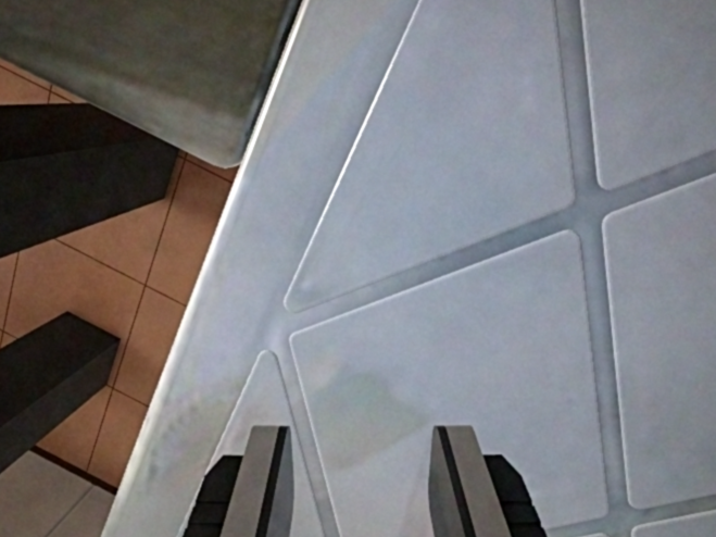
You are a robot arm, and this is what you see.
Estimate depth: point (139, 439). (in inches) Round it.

8 in.

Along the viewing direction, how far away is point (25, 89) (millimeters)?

999 mm.

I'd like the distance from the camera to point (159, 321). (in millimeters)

1119 mm.

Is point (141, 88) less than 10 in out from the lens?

Yes.

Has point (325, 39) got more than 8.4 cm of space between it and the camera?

Yes.

